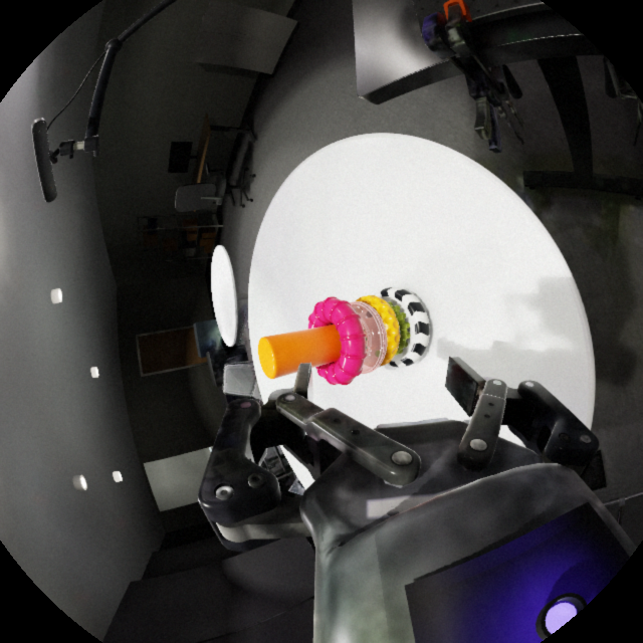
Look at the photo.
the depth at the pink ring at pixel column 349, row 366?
Roughly 0.254 meters from the viewpoint.
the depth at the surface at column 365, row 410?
Roughly 0.436 meters from the viewpoint.
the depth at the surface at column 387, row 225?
Roughly 0.339 meters from the viewpoint.
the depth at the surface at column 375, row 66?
Roughly 0.271 meters from the viewpoint.
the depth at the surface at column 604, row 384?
Roughly 0.676 meters from the viewpoint.
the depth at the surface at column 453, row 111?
Roughly 1.048 meters from the viewpoint.
